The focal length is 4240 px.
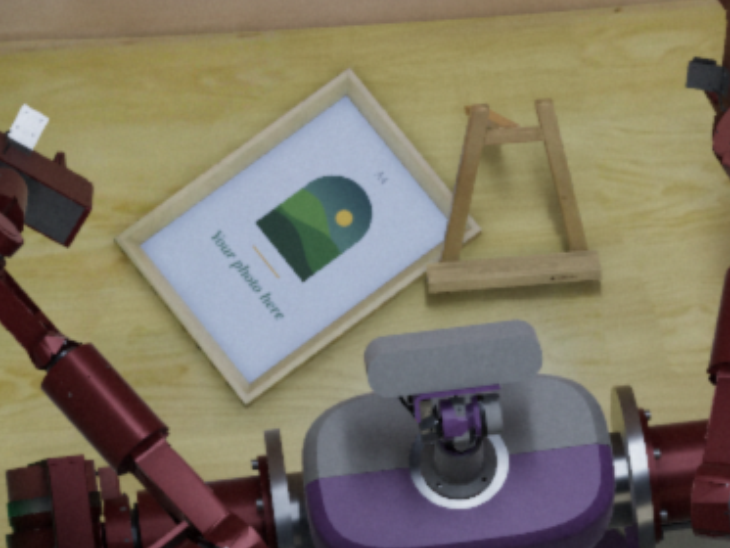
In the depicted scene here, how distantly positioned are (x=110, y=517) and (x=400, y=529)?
0.914ft

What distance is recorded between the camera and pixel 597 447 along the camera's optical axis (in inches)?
152.72

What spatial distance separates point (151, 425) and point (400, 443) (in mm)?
326

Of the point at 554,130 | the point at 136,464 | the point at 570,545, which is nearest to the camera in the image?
the point at 136,464

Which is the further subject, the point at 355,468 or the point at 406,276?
the point at 406,276

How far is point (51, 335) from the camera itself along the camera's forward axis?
3.68 metres

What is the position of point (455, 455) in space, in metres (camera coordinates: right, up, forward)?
(0.081, -0.163, 3.815)

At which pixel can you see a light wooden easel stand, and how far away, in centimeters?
(515, 273), 441.9 centimeters

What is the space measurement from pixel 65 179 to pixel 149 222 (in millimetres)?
589

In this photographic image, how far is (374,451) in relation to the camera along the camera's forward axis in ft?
12.74

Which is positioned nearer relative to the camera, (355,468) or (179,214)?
(355,468)

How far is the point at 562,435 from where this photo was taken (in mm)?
3885

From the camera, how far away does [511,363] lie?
147.17 inches

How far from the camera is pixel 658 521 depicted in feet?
12.90

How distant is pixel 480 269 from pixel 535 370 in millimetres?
701

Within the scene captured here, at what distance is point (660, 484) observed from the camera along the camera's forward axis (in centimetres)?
393.5

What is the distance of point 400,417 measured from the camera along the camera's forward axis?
12.779 ft

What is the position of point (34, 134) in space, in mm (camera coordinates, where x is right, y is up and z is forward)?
(-304, 129, 3911)
